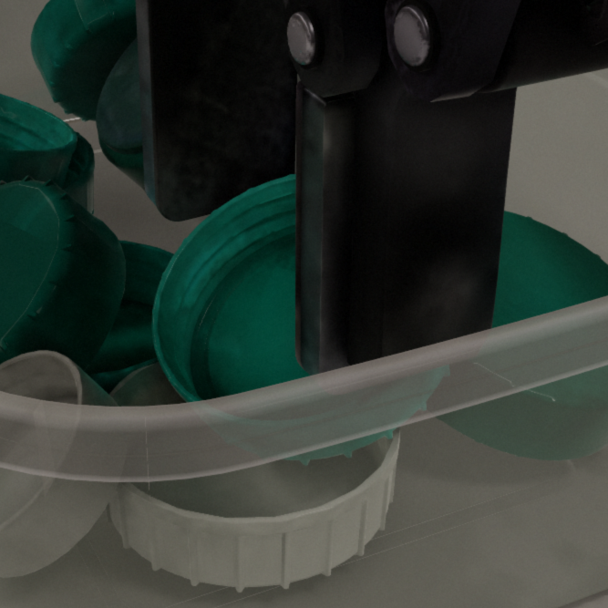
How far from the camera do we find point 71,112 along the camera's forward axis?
276mm

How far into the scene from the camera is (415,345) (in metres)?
0.144

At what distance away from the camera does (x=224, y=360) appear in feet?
0.603

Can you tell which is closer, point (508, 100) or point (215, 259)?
point (508, 100)

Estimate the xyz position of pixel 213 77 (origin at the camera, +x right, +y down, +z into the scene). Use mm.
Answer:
(-12, -31, 181)

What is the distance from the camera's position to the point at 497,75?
111 mm

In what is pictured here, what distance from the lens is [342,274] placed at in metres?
0.144

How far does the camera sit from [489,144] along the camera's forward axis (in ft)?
0.444

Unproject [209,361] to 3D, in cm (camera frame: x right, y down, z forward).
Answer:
(-1.3, 0.8, 18.4)

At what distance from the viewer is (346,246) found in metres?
0.143

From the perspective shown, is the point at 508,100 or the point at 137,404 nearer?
the point at 508,100

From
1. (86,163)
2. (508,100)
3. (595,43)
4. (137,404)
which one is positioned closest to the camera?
(595,43)

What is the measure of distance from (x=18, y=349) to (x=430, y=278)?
2.43 inches

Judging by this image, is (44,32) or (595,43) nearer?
(595,43)

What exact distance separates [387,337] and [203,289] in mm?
52

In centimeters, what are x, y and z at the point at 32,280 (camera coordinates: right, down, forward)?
(-3.7, -0.3, 17.8)

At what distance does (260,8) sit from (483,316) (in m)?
0.059

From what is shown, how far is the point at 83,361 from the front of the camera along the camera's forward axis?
0.180 m

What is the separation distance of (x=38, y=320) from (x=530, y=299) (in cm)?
7.0

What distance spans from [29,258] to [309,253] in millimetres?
53

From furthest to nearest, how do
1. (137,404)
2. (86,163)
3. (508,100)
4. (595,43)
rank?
1. (86,163)
2. (137,404)
3. (508,100)
4. (595,43)

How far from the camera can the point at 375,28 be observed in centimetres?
12.3
